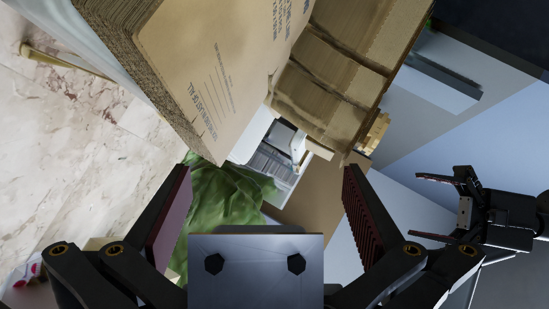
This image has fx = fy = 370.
Q: Less than 0.8 ft from the camera: is that where the cardboard blank located at (140, 47) is? (Y/N)
A: Y
Q: How far is the spot at pixel (32, 133) from me, looking through this camera? (Unit: feet) A rough figure will do. Just the number.
A: 4
Q: Estimate how far from the lens the spot at pixel (110, 207) is. (Unit: feet) A rough figure will do. Just the number.
A: 6
